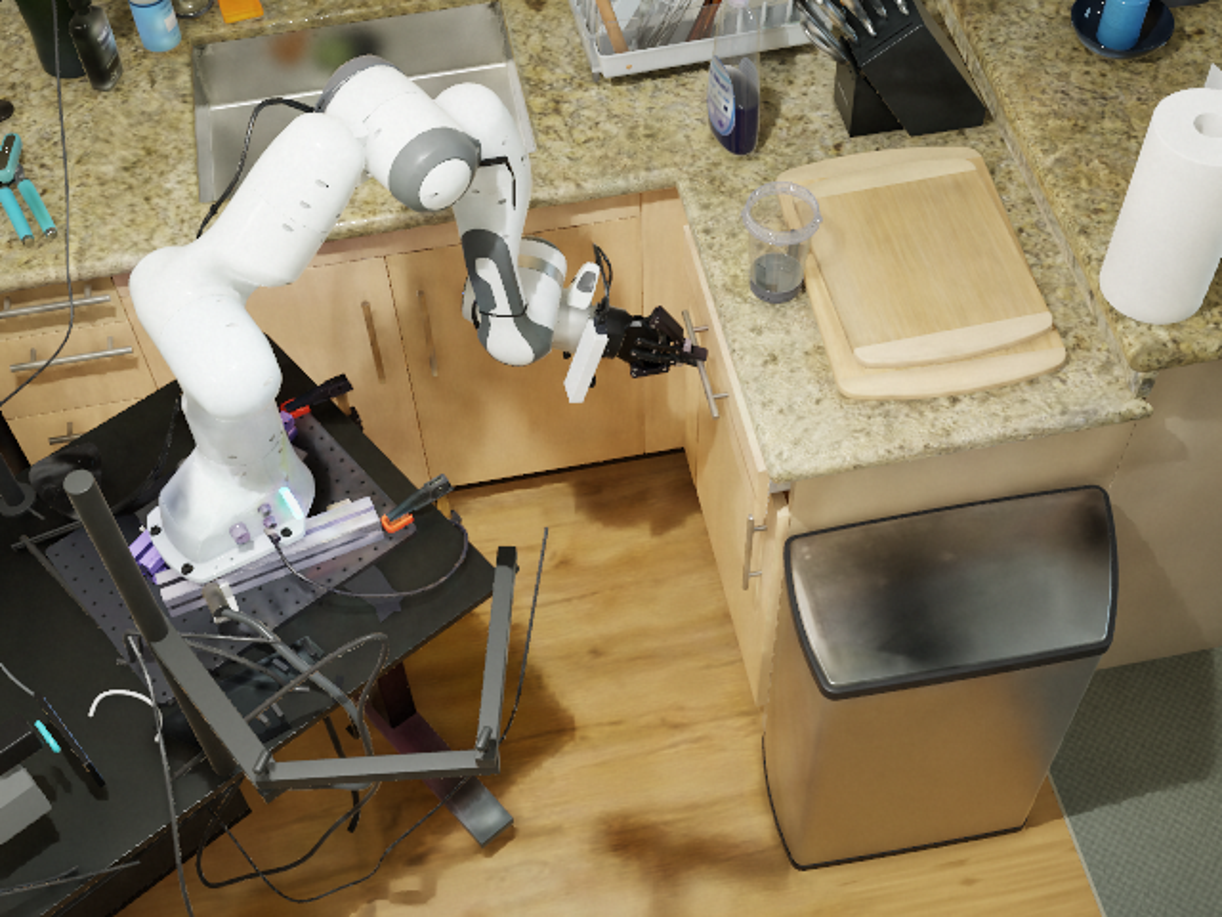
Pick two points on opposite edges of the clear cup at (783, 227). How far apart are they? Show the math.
Real span ≈ 16.8 cm
Opposite edges: (778, 181), (791, 299)
Apparent span = √((791 - 778)² + (299 - 181)²) = 119 px
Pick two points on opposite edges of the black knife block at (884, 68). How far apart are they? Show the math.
Real span ≈ 20.1 cm
Opposite edges: (836, 68), (968, 68)
Apparent span = 968 - 836 = 132 px
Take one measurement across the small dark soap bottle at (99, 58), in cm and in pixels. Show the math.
Real span ≈ 13.1 cm
Opposite edges: (85, 15), (110, 90)
Apparent span = √((110 - 85)² + (90 - 15)²) = 79 px
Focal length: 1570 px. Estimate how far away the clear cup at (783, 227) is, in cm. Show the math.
Depth = focal length · real span / apparent span = 1570 · 16.8 / 119 = 221.6 cm
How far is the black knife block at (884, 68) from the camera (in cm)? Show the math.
Depth = focal length · real span / apparent span = 1570 · 20.1 / 132 = 239.1 cm
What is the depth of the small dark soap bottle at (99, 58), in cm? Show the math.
Depth = focal length · real span / apparent span = 1570 · 13.1 / 79 = 260.3 cm
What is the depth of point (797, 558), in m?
2.210
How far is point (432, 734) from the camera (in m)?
2.689
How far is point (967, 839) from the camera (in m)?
2.620
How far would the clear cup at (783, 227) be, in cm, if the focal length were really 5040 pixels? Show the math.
Depth = focal length · real span / apparent span = 5040 · 16.8 / 119 = 711.5 cm
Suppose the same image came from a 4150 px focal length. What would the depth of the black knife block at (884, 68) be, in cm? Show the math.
Depth = focal length · real span / apparent span = 4150 · 20.1 / 132 = 631.9 cm
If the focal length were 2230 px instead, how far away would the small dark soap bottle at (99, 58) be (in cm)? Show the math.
Depth = focal length · real span / apparent span = 2230 · 13.1 / 79 = 369.8 cm
